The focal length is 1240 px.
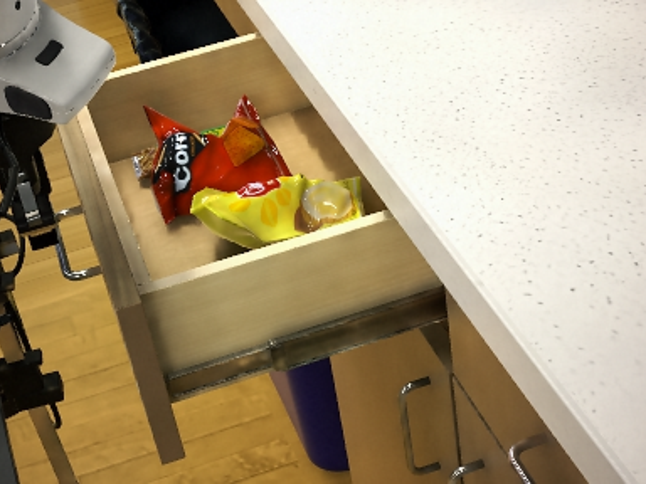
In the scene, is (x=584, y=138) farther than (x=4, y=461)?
Yes

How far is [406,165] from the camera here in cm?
85.2

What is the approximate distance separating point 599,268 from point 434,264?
116 millimetres

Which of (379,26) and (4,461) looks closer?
(4,461)

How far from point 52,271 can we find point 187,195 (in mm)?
1296

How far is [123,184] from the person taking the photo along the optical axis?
1.18 metres

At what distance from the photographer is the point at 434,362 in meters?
1.00

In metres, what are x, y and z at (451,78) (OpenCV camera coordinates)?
(0.098, -0.125, 0.944)

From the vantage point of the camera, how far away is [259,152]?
1.12 metres

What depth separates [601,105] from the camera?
881mm

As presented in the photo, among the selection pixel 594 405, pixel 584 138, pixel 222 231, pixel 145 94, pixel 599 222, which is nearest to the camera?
pixel 594 405

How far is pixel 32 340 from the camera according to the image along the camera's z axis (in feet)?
7.09

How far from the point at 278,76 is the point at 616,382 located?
65.2 centimetres

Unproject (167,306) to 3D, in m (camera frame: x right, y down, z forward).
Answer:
(-0.113, 0.047, 0.894)

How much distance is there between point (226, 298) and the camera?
0.91 metres

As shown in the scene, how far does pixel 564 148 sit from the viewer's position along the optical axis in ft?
2.76

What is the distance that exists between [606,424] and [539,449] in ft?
0.62

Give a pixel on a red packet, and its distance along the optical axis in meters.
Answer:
(229, 163), 1.101 meters
